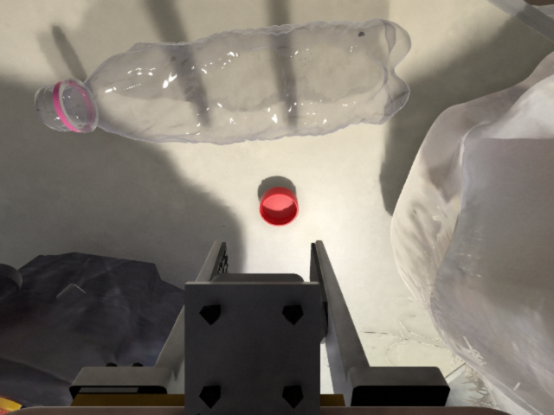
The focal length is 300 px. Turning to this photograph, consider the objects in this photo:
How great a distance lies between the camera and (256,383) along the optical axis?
6.0 cm

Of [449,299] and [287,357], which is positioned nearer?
[287,357]

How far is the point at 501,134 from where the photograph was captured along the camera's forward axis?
16.7cm

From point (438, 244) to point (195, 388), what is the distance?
0.532 feet

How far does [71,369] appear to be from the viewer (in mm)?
151

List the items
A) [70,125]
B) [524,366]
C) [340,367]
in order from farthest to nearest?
[524,366], [70,125], [340,367]

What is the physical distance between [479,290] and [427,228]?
121 mm

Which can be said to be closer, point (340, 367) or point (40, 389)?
point (340, 367)

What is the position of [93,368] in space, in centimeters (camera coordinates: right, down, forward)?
(-5.4, 4.8, 8.9)

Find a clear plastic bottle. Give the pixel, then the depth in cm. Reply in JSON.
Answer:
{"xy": [168, 94], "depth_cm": 15.2}

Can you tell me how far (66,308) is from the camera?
178 mm

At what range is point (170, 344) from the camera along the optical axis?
0.104 m

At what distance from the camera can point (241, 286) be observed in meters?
0.060

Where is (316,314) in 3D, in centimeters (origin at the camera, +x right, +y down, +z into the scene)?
(0.8, 2.1, 6.0)

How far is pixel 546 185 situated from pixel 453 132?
0.101m

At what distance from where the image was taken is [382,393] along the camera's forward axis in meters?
0.085

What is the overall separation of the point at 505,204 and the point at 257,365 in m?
0.254

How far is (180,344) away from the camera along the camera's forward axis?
4.09 inches

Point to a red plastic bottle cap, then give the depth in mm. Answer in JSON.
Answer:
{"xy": [279, 204], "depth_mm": 243}
